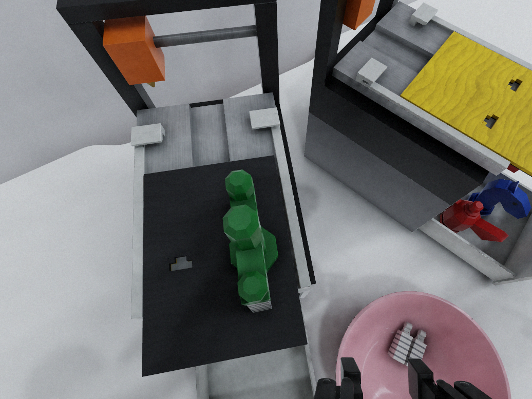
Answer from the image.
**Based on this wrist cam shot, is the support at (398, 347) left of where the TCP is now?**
No

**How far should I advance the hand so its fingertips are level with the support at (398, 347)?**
The along-axis distance from the fingertips to the support at (398, 347) works out to 0.149 metres.

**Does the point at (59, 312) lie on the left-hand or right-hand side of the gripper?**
Measured against the claw, the point at (59, 312) lies left.

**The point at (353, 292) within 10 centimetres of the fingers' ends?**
No

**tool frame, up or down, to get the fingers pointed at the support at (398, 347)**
In gripper coordinates, the vertical direction toward the support at (398, 347) is down.

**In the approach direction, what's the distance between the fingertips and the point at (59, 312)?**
Measured along the approach axis, the fingertips are short of the point at (59, 312) by 0.168 metres.

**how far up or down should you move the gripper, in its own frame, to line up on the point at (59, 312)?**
The gripper's vertical error to the point at (59, 312), expressed in its own frame, is 0.018 metres down.

